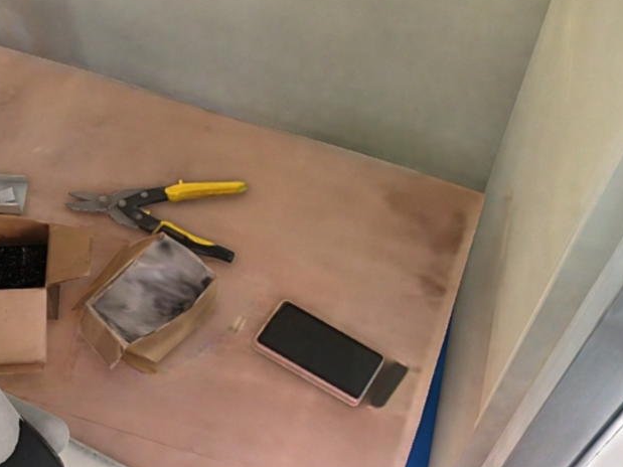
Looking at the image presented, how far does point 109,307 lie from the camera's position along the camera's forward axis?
117.8 centimetres

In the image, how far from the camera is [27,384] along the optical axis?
119.9cm

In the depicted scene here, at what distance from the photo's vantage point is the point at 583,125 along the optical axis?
977mm

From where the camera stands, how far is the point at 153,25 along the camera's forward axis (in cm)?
175.4

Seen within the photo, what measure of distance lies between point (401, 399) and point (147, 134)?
0.534m

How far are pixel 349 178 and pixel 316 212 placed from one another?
79 millimetres

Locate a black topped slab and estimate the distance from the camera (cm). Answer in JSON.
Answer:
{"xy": [342, 362], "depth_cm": 122.1}

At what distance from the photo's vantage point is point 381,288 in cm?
130.8

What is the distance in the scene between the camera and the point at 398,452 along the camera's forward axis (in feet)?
3.888

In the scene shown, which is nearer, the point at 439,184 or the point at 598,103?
the point at 598,103

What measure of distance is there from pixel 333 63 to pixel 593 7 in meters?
0.711

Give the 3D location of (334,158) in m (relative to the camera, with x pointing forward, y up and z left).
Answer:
(1.415, 0.110, -0.036)

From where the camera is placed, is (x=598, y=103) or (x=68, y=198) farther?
(x=68, y=198)

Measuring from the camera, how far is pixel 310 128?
189.3cm

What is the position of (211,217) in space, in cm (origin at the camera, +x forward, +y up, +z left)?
(134.3, 2.0, 13.6)

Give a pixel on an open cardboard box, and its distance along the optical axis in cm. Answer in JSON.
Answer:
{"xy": [18, 321], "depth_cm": 117.0}

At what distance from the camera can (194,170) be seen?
1383 millimetres

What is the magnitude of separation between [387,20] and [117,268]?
67.5 cm
